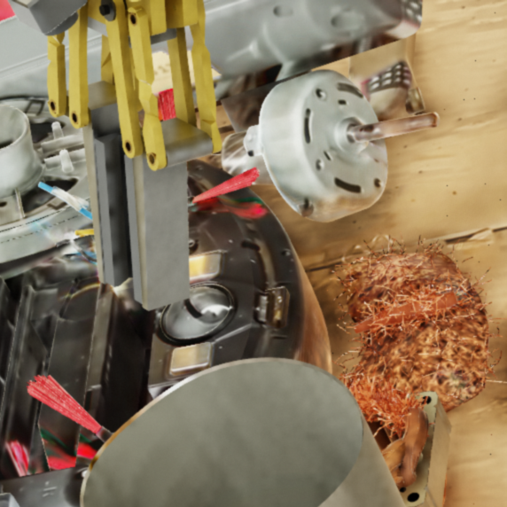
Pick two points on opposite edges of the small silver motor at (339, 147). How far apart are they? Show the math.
Physical size ≈ 8.2 cm
Edges: (263, 102), (387, 175)
Apparent size = √((387 − 263)² + (175 − 102)²) = 144 px
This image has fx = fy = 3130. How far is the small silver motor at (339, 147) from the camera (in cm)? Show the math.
Depth = focal length × physical size ÷ apparent size = 3130 × 8.2 ÷ 144 = 178.2 cm
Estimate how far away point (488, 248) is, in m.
1.659
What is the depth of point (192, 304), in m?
1.595
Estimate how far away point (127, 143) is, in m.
1.299
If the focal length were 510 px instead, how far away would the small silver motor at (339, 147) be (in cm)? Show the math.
Depth = focal length × physical size ÷ apparent size = 510 × 8.2 ÷ 144 = 29.0 cm
